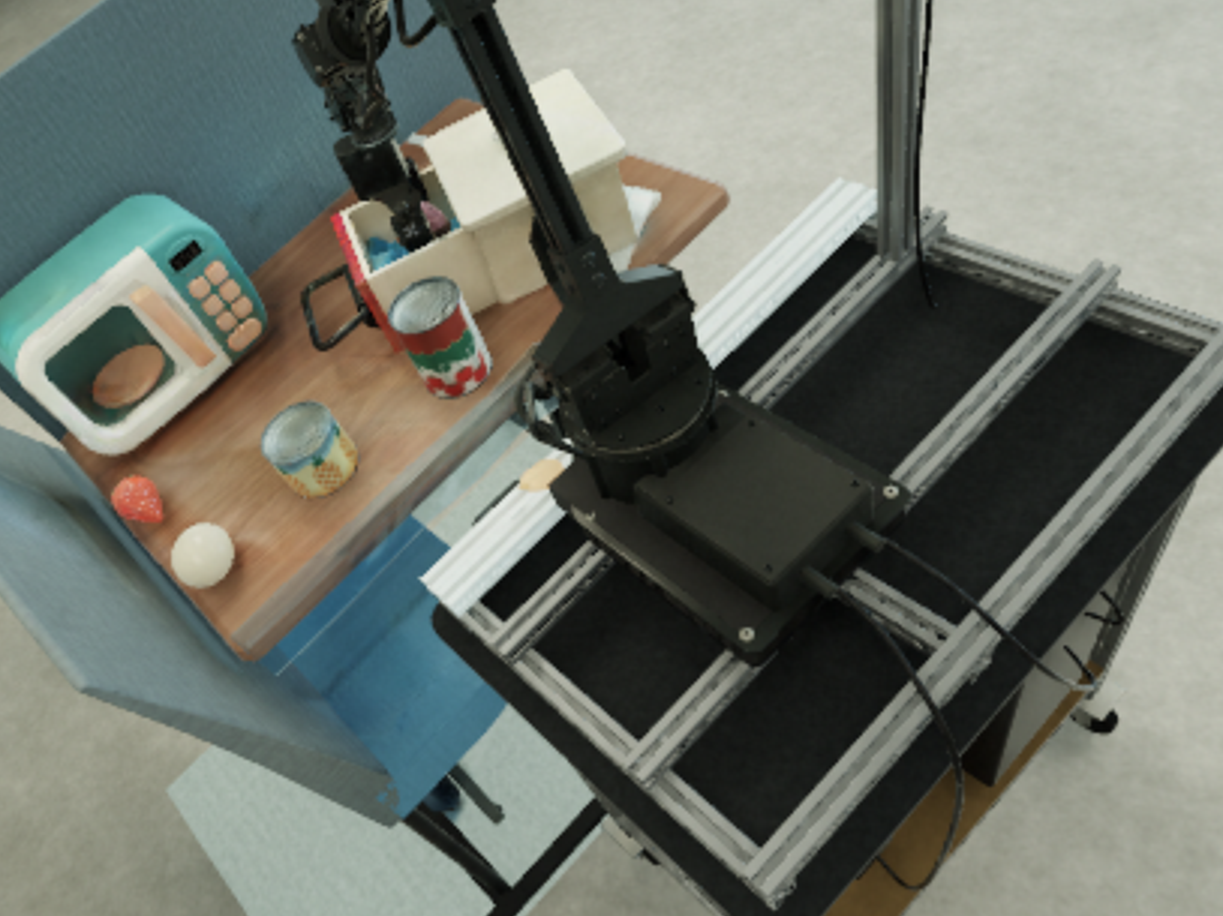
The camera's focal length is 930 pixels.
### Looking at the teal toy microwave, how wide is it?
a) 4.8 inches
b) 8.5 inches
b

### the yellow pineapple can near 301,439, width
a) 6.1 inches
b) 3.2 inches
b

### In three-dimensional space, how far apart are the yellow pineapple can near 301,439 and the teal toy microwave near 91,364?
a) 3.8 inches
b) 9.1 inches
c) 5.9 inches
d) 2.5 inches
b

